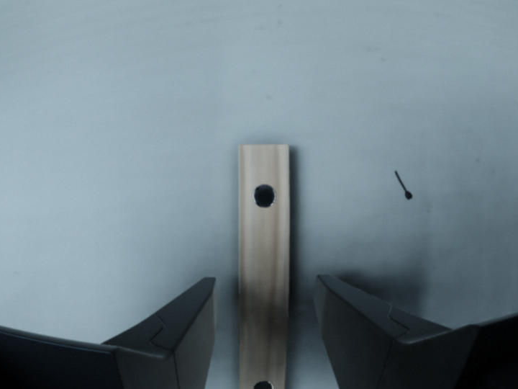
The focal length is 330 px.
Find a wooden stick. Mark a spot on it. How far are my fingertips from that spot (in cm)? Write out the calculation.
Where the fingertips would meet: at (266, 290), depth ≈ 10.9 cm
Wooden stick: at (260, 159), depth ≈ 11.2 cm
Ahead = object depth - fingertip depth = 11.2 - 10.9 = 0.3 cm
Right of the fingertips ≈ -0.2 cm
Down from the fingertips ≈ -4.5 cm
Distance = √(ahead² + right² + down²) = √(0.3² + (-0.2)² + (-4.5)²) = 4.5 cm
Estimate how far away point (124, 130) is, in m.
0.120
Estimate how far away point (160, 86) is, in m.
0.121
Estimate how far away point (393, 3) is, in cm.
12.0
